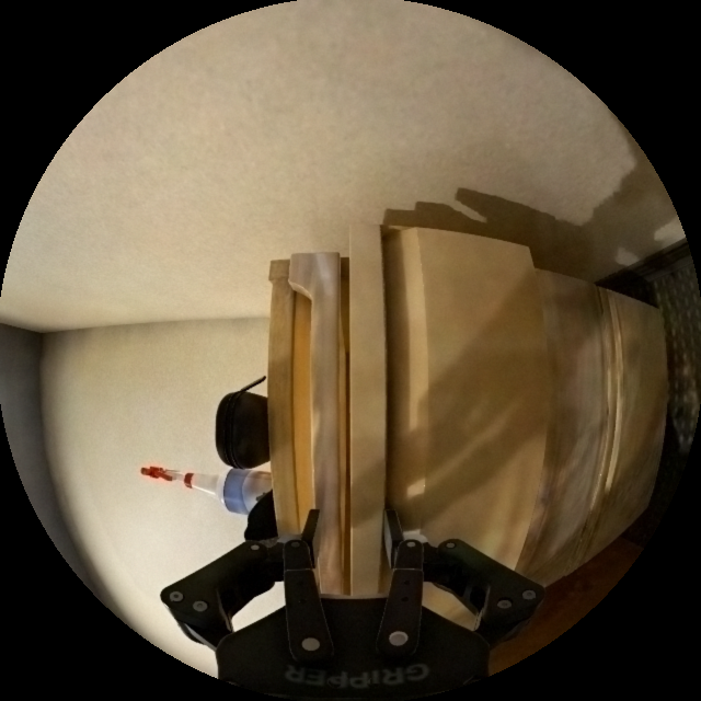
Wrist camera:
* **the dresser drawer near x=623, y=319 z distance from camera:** 0.167 m
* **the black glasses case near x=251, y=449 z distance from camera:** 0.150 m
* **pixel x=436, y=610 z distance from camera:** 0.106 m
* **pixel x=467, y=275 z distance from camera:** 0.135 m
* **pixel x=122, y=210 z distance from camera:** 0.177 m
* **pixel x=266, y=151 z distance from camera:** 0.160 m
